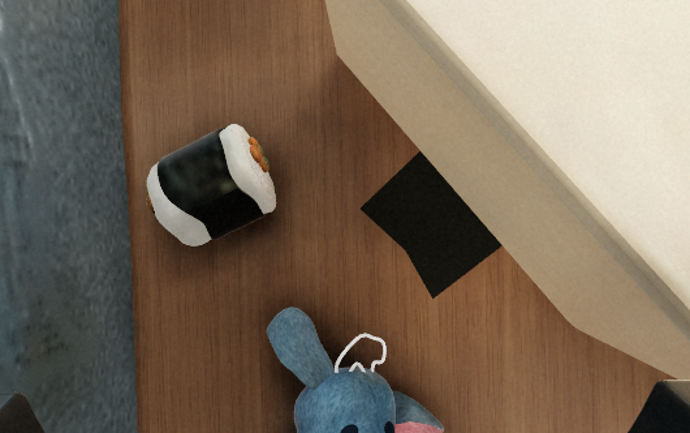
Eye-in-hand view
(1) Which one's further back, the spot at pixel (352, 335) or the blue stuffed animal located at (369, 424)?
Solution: the spot at pixel (352, 335)
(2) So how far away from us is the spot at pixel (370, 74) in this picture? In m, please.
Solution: 0.149m
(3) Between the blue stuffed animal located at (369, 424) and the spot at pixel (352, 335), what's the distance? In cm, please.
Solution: 3.6cm
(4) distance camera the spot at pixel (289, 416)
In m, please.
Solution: 0.170m
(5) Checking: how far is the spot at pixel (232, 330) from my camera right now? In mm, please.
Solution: 173mm
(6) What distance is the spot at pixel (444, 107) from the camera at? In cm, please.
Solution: 10.9cm
